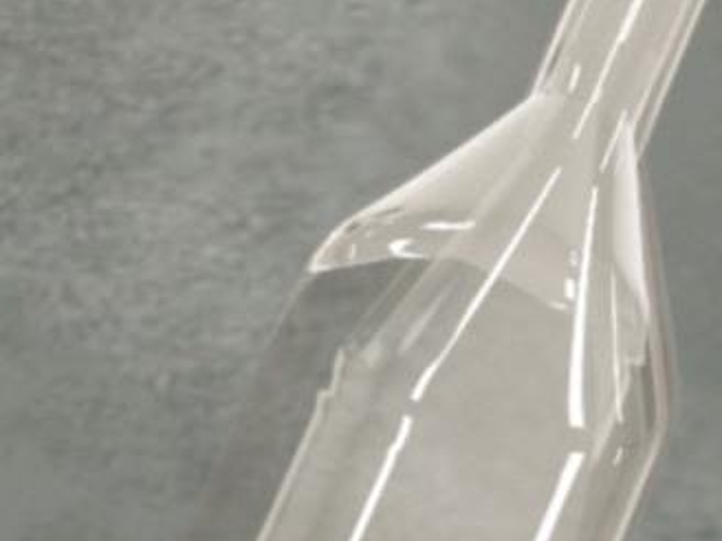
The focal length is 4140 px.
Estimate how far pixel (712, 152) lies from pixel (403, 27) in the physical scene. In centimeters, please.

3.6cm

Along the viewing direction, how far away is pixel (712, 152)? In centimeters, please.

40.4cm

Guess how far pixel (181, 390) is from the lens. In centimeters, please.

39.8cm

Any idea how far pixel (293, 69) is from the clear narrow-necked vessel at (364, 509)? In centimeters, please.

5.6cm

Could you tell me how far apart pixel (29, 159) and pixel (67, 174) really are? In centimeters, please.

0.5cm

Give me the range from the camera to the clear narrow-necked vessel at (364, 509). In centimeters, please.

38.3cm

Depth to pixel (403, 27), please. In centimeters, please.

42.0cm

